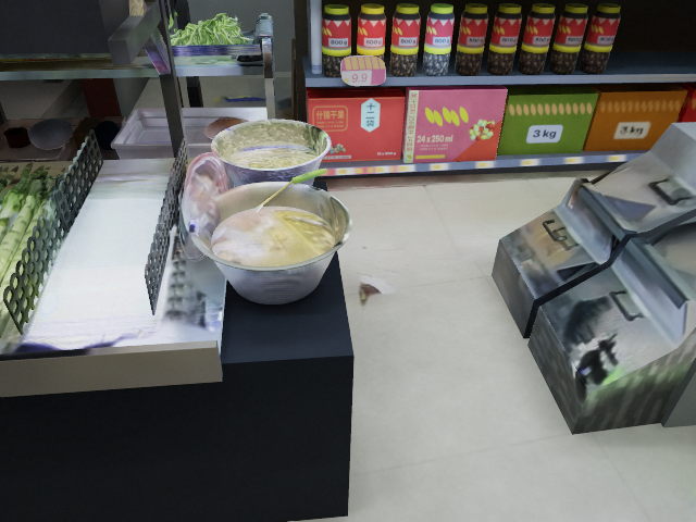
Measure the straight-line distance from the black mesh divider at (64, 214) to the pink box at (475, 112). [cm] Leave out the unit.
211

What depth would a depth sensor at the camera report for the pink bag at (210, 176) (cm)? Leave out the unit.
134

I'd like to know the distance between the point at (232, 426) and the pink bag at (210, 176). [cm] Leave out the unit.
59

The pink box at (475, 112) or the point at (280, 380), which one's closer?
point at (280, 380)

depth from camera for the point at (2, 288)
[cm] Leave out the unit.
114

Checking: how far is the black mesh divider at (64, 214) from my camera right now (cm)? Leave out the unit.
135

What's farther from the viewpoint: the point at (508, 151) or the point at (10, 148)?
point at (508, 151)

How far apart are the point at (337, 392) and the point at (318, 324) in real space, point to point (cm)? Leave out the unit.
15

